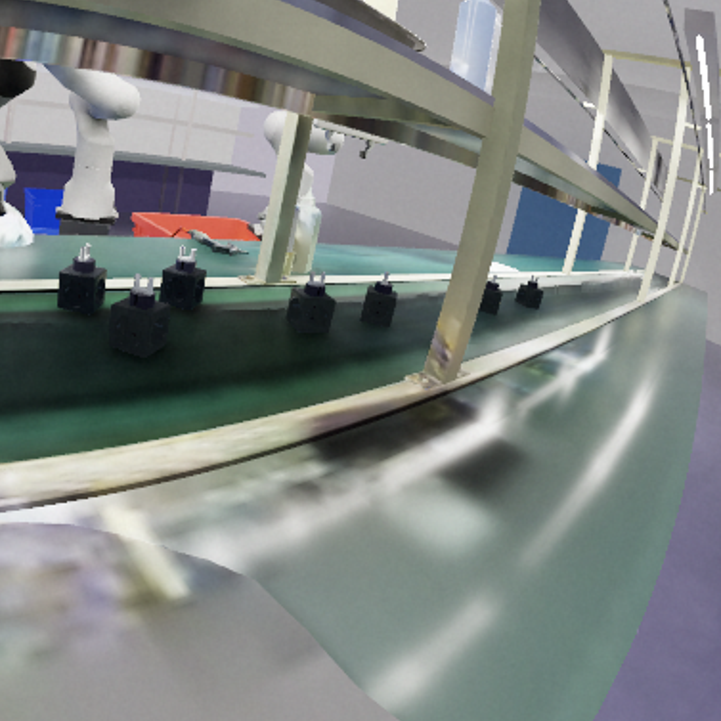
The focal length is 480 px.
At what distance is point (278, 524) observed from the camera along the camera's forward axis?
0.363m

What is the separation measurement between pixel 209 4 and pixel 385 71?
0.638 ft

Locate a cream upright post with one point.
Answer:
[285,182]

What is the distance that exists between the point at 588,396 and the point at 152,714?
2.595 ft

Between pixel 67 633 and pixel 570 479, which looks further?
pixel 570 479

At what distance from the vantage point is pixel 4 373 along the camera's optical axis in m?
0.405

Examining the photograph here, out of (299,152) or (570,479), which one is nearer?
(570,479)

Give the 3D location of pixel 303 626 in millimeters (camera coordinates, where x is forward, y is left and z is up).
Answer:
(281, 29, -174)

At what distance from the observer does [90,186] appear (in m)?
1.068

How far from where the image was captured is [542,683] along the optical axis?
0.876 feet

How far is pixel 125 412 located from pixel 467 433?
39.2cm

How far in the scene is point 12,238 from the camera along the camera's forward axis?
0.752 m

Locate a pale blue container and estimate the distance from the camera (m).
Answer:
(480, 18), 0.583 m

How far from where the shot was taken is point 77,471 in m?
0.325

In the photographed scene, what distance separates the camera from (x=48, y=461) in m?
0.320

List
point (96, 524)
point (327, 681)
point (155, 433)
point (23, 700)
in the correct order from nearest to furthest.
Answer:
point (23, 700) < point (327, 681) < point (96, 524) < point (155, 433)

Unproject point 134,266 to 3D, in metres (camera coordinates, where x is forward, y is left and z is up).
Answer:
(0.853, 0.441, 0.177)

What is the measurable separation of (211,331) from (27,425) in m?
0.338

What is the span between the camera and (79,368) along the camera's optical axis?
469 millimetres
